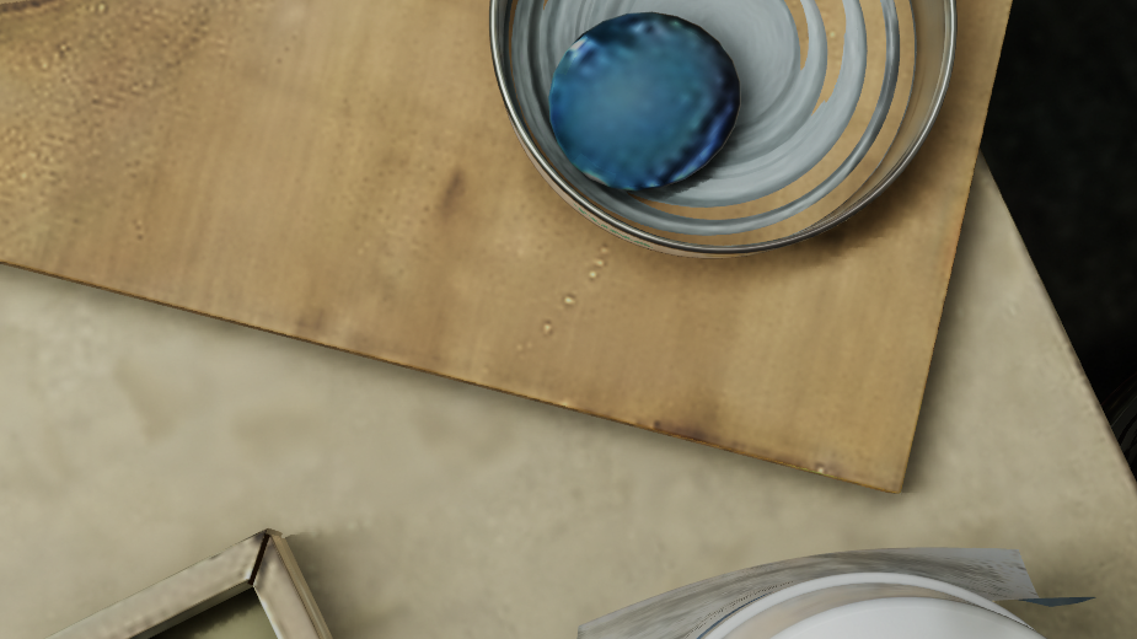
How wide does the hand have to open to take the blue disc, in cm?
3.7 cm
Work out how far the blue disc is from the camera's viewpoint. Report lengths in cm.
66.0 cm
